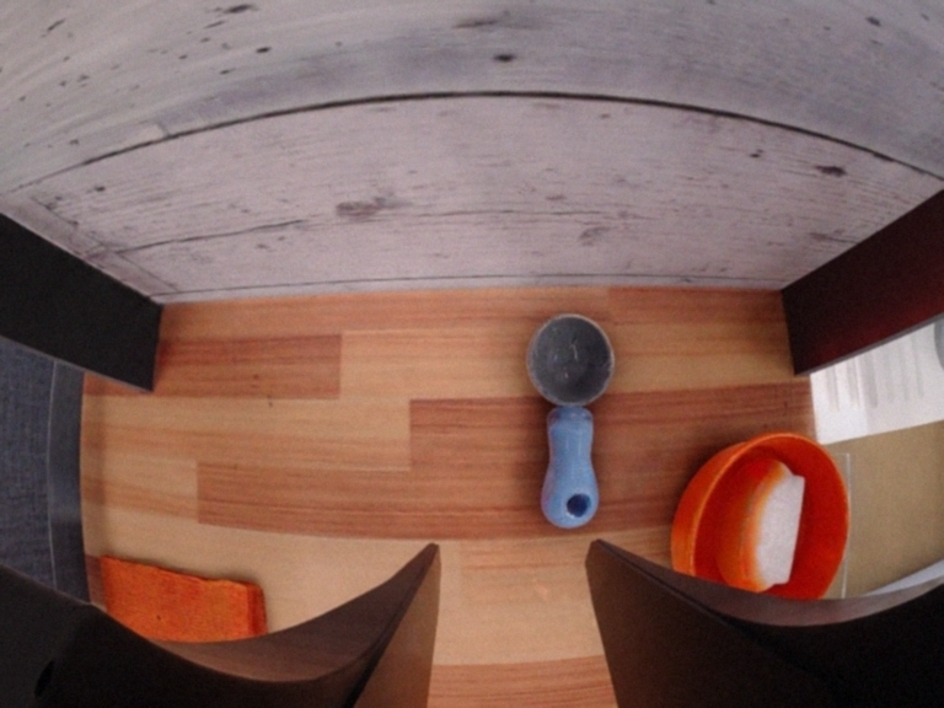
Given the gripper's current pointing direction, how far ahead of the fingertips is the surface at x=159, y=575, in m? 0.018 m
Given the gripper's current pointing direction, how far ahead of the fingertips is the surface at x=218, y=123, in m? 0.026 m
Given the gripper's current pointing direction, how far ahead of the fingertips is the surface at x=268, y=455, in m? 0.066 m
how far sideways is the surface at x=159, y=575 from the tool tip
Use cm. 16.6 cm to the left
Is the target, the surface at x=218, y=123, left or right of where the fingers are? left
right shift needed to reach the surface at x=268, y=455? no
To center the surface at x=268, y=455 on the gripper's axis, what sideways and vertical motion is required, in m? 0.103 m to the left, 0.029 m down
